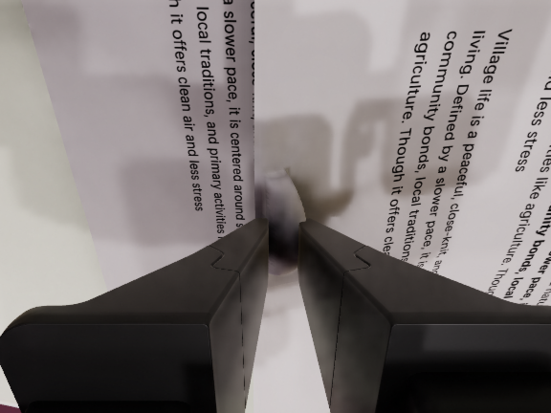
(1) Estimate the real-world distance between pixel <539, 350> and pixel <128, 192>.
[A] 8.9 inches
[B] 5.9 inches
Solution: [B] 5.9 inches
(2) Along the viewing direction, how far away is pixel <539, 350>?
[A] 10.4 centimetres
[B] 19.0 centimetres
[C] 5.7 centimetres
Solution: [C] 5.7 centimetres
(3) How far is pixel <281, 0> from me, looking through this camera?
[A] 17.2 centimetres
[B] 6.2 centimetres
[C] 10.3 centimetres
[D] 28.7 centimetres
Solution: [C] 10.3 centimetres
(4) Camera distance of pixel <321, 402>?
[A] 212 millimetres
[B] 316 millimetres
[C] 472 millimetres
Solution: [A] 212 millimetres
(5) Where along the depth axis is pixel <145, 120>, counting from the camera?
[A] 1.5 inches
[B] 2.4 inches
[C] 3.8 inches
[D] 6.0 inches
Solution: [D] 6.0 inches
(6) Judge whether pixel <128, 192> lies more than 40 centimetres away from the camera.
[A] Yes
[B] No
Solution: [B] No
